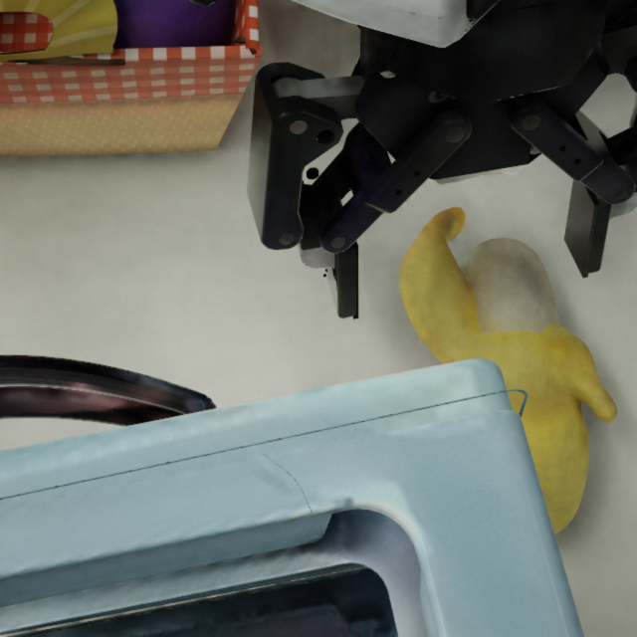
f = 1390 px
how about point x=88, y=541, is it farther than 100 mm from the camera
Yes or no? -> Yes
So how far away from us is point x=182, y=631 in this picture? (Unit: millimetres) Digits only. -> 460
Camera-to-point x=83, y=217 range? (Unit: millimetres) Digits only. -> 586
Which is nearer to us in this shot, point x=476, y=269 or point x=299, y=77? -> point x=299, y=77
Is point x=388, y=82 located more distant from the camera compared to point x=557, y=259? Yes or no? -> No
